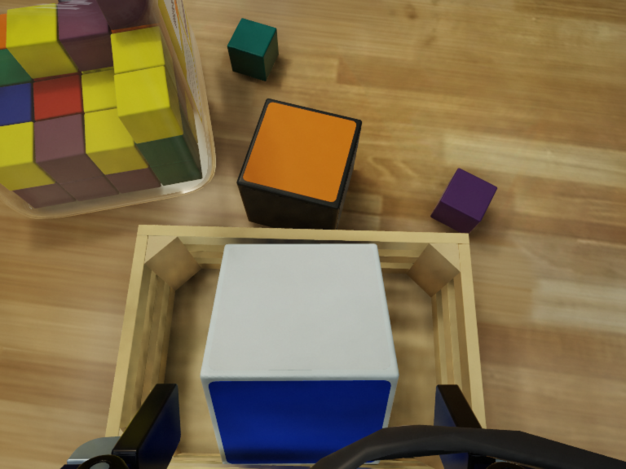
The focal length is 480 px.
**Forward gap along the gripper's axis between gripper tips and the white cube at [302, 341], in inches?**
Approximately 0.3 in

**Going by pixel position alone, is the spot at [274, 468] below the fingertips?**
Yes

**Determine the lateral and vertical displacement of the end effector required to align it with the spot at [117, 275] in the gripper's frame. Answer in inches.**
Left by 4.4 in, up by 0.6 in

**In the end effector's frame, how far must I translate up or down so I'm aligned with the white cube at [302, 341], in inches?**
Up by 0.7 in

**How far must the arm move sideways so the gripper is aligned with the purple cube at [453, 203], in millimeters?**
Right by 82 mm

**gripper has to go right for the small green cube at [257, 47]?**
No

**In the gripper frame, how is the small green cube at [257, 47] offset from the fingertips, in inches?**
Left by 1.3 in, up by 6.0 in, forward by 6.4 in

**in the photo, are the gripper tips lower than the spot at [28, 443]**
No

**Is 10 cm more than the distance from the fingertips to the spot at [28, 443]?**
No

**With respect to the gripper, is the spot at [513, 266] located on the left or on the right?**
Right

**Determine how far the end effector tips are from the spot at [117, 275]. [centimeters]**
Approximately 15.9 cm

